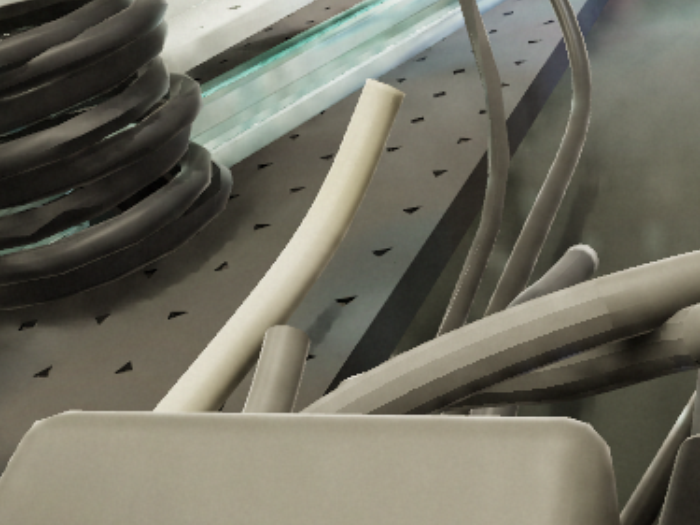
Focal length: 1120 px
Query: How far is the spot at 689,165 from where the picture was taken? (in inches)
Result: Approximately 12.9 inches
Query: Check whether the distance from the camera to the spot at 379,236 exceeds 20 inches. (yes/no)
Result: No
Query: please estimate depth for the spot at 280,389
(in inches)
Result: Approximately 7.7 inches
Query: What's the straight distance from the spot at 689,165 over to the spot at 391,408? (in inches)
Result: Approximately 8.8 inches
Query: Could you estimate how far the spot at 260,269 is from the camera? (in inches)
Result: Approximately 12.7 inches
